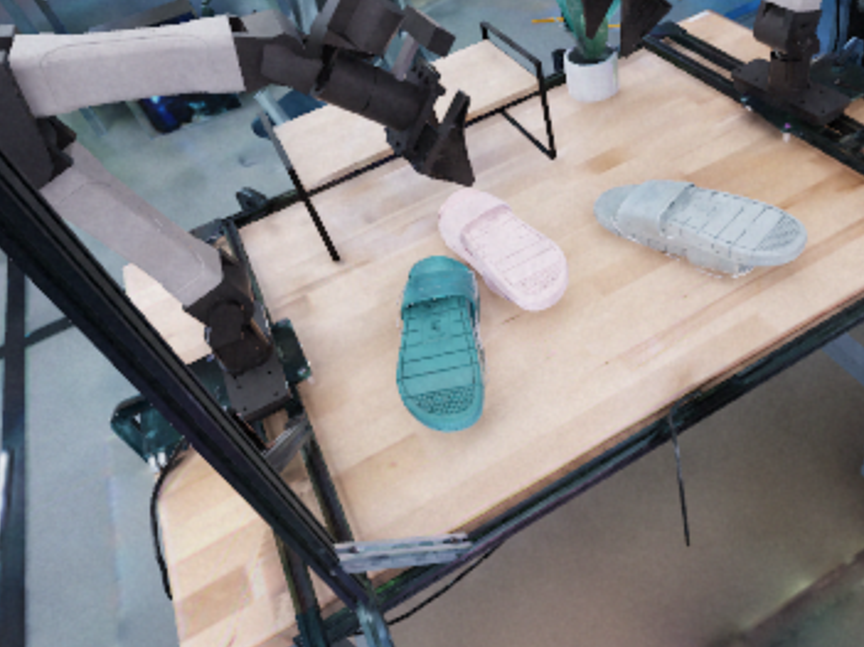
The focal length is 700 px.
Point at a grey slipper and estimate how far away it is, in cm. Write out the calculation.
Pixel: (633, 207)
Endpoints: (637, 243), (646, 182)
Size in the image = √((646 − 637)² + (243 − 182)²) = 62 px
Real size ≈ 9.0 cm
Distance = focal length × real size / size in the image = 700 × 9.0 / 62 = 101.6 cm
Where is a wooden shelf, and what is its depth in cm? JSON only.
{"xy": [318, 158], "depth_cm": 103.6}
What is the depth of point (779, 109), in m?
1.13
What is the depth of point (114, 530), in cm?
183.1
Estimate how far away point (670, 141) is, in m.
1.16
